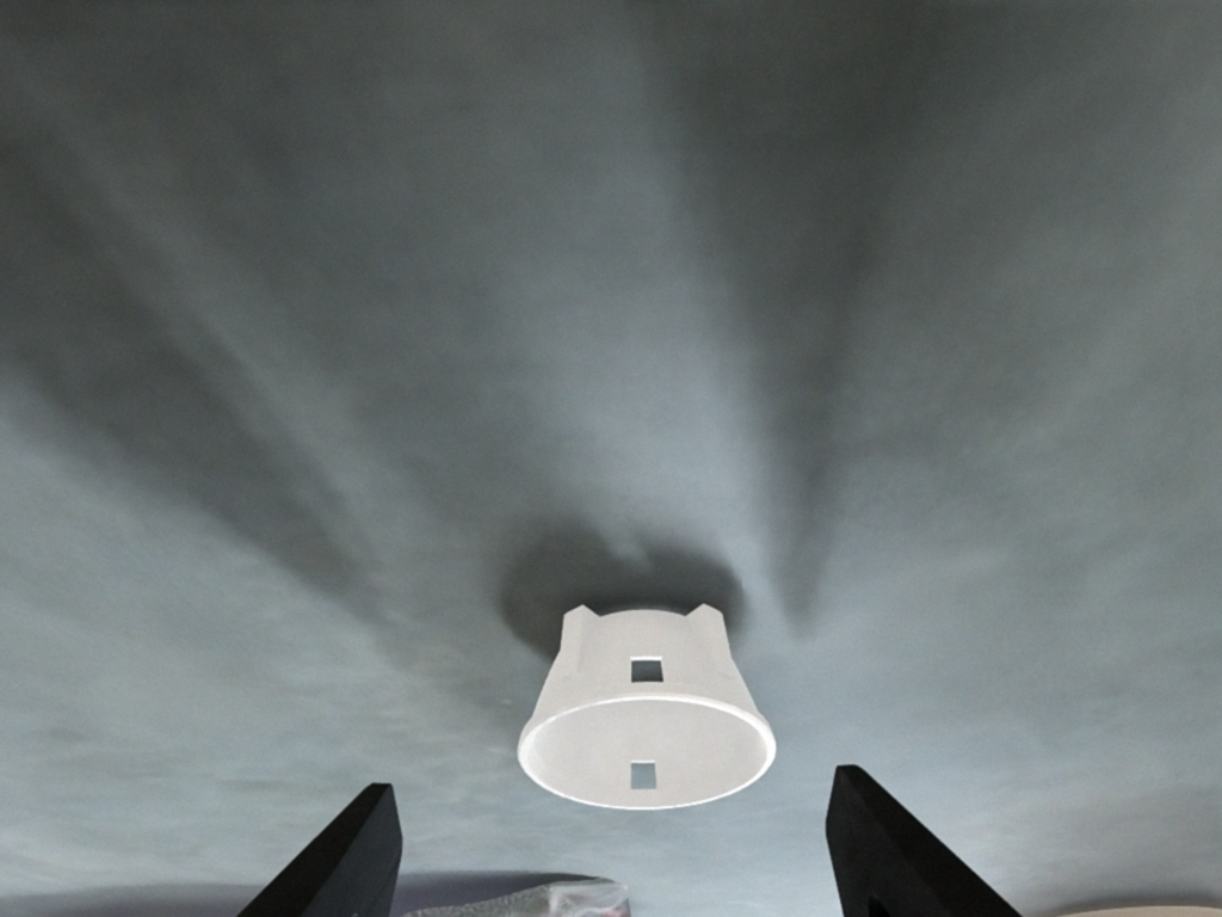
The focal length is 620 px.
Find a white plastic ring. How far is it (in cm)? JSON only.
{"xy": [702, 709], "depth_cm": 10.9}
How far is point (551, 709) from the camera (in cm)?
8.5
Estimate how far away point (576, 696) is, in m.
0.083
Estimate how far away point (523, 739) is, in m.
0.089
